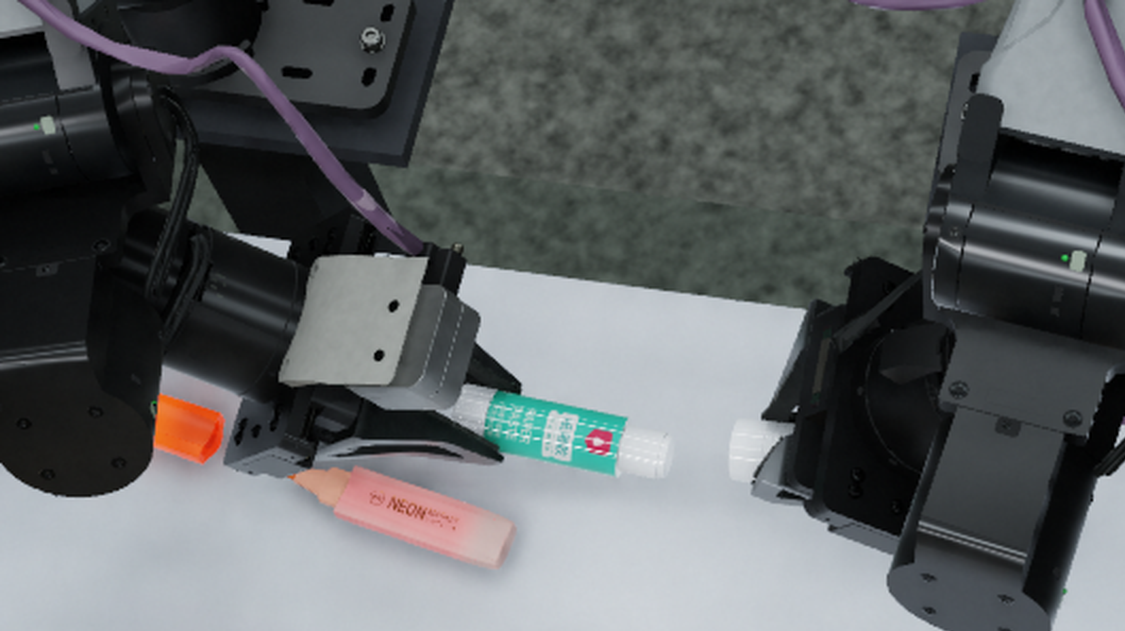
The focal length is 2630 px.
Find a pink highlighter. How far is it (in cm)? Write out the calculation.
Pixel: (383, 498)
Opposite edges: (391, 537), (409, 484)
Span in the image = sqrt((409 - 391)^2 + (537 - 484)^2) = 56 px
Actual span ≈ 2.5 cm
Depth = focal length * actual span / span in the image = 2630 * 2.5 / 56 = 117.4 cm
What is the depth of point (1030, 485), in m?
0.837
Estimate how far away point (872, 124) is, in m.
1.955
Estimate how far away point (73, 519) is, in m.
1.193
